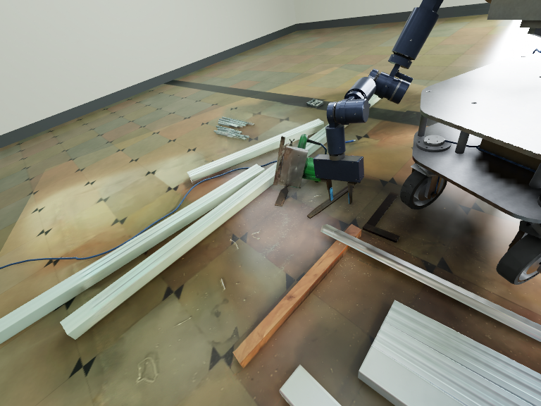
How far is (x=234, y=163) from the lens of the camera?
1472mm

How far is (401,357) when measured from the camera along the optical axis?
59.2cm

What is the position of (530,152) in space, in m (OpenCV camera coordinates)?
(0.486, -0.094, 0.485)

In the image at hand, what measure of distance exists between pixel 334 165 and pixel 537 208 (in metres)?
0.491

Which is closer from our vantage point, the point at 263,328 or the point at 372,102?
the point at 263,328

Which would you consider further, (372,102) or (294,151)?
(372,102)

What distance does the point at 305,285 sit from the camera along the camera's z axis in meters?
0.786

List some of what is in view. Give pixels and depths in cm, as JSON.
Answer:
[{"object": "long white molding", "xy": [116, 295], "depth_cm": 89.1}, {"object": "dark steel file", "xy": [313, 213], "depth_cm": 105.7}, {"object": "green circular saw", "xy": [298, 165], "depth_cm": 114.5}, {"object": "wooden batten", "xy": [334, 251], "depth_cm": 86.2}]

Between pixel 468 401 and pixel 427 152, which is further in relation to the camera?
pixel 427 152

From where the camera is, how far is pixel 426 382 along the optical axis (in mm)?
549

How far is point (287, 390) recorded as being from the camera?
0.585 metres

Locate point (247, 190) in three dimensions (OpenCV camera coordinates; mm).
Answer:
(-106, -57, 1204)

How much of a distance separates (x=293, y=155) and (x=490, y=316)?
32.17 inches

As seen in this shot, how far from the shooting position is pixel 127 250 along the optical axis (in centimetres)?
105.3

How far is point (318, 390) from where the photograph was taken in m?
0.576

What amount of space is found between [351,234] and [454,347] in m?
0.407

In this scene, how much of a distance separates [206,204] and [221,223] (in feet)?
0.451

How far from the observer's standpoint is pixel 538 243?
1.950ft
